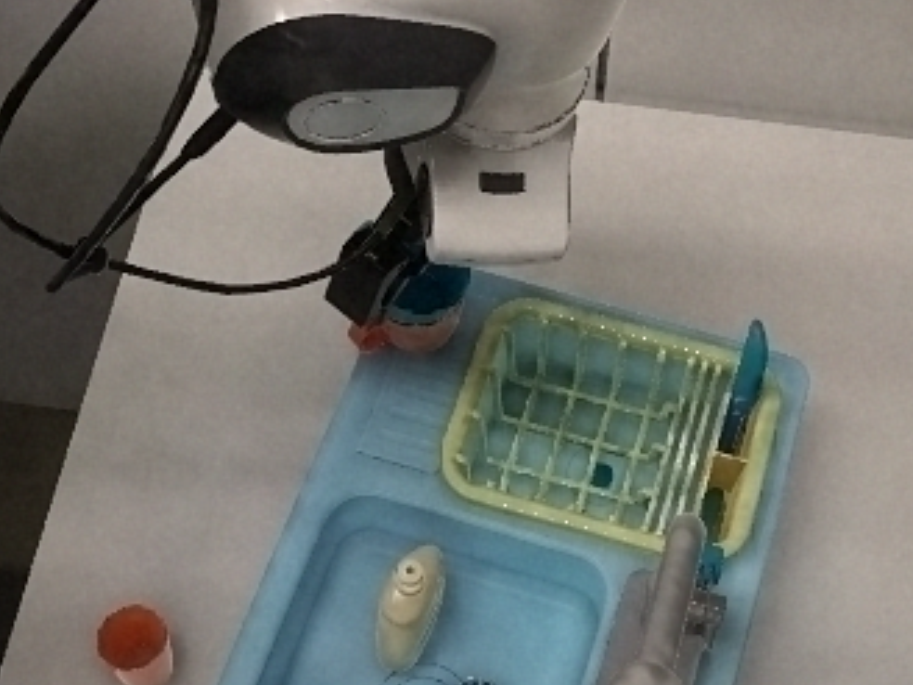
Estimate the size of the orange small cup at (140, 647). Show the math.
Real size ≈ 5.2 cm
Edge pixels: (108, 615), (169, 676)
Apparent size = √((169 - 108)² + (676 - 615)²) = 86 px
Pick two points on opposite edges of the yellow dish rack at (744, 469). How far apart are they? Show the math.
Real size ≈ 18.5 cm
Edge pixels: (459, 390), (765, 472)
Apparent size = √((765 - 459)² + (472 - 390)²) = 317 px
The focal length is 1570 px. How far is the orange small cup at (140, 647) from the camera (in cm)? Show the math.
Distance = focal length × real size / apparent size = 1570 × 5.2 / 86 = 94.9 cm
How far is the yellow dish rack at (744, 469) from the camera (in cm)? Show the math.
Distance = focal length × real size / apparent size = 1570 × 18.5 / 317 = 91.6 cm
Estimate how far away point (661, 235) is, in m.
1.13
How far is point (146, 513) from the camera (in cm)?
100.4
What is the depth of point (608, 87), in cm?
117.7
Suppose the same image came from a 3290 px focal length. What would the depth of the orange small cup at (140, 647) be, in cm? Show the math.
Distance = focal length × real size / apparent size = 3290 × 5.2 / 86 = 198.9 cm
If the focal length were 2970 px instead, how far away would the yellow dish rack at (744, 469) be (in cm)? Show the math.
Distance = focal length × real size / apparent size = 2970 × 18.5 / 317 = 173.3 cm
